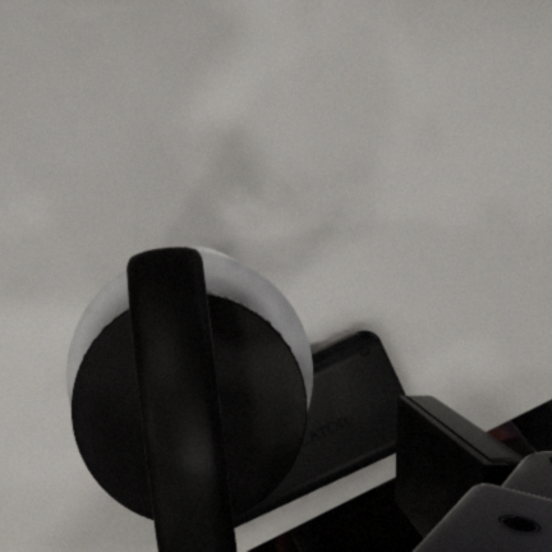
Q1. Homework: in the wrist camera image, how far above or below the gripper axis is point (260,212)? Roughly is fine.
A1. up 6 cm

Q2. Is point (58,42) positioned to the left or right of the gripper in this frame?
A2. left

Q3. Please say if point (412,312) is on the left or right of the tool.
A3. right

Q4. Along the line the hand is pointing, how far ahead of the fingertips does point (260,212) lie? Roughly is fine.
A4. 28 cm

Q5. Where is point (260,212) left-right relative to the gripper fingers, and how far? Roughly is fine.
A5. right 5 cm

Q6. Determine if the end effector, advanced 20 cm along its pointing direction, would still be short of point (58,42).
A6. yes

